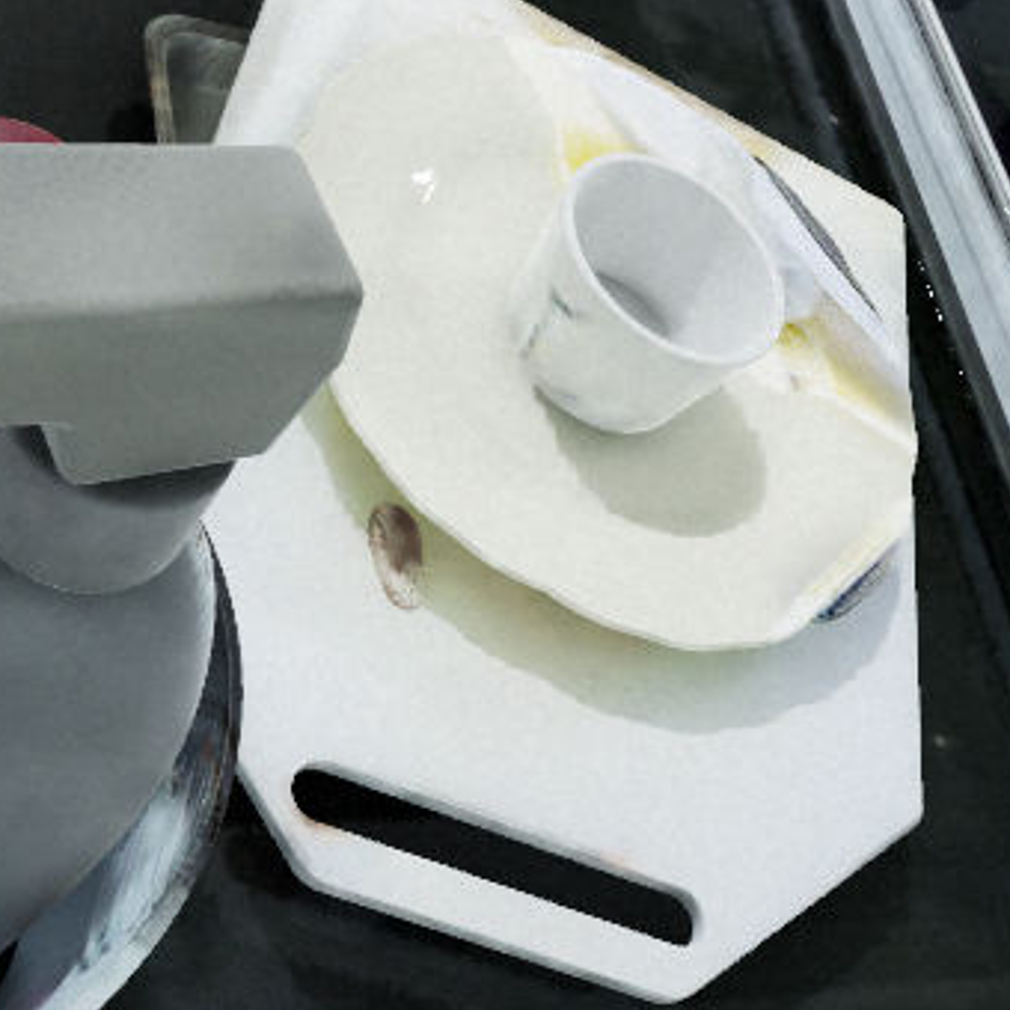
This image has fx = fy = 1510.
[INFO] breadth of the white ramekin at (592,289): 8.9cm
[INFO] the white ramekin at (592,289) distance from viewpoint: 44.1cm
